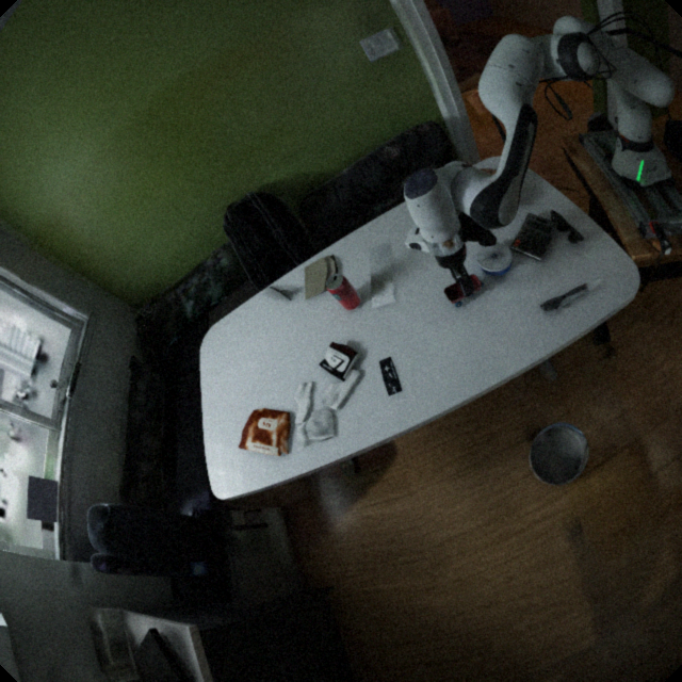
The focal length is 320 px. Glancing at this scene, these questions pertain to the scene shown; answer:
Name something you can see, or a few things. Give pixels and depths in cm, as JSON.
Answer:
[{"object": "brown packet", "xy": [263, 435], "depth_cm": 94.4}, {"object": "long black cushion", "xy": [384, 189], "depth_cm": 146.0}, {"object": "calculator", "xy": [531, 232], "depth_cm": 79.4}, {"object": "red soda can", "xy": [345, 297], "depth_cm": 95.2}]

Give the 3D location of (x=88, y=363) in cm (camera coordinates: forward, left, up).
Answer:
(143.7, 141.9, -12.9)

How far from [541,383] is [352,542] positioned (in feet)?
3.843

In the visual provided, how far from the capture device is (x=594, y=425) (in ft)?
3.502

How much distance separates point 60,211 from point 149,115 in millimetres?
740

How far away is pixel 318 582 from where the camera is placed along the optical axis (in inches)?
52.49

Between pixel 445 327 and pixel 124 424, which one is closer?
pixel 445 327

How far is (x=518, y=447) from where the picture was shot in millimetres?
1212

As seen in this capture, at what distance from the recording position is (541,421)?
47.37 inches

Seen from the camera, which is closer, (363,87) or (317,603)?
(317,603)

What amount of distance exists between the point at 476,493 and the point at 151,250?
2088mm

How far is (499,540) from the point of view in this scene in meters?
1.070

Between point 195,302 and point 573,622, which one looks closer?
point 573,622

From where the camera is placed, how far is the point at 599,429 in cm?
104.7

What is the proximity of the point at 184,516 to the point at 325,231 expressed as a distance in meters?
1.455

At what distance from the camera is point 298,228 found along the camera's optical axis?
53.45 inches

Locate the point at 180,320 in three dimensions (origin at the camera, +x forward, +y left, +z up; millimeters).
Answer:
(1776, 960, 124)

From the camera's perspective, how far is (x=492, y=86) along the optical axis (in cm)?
41.8
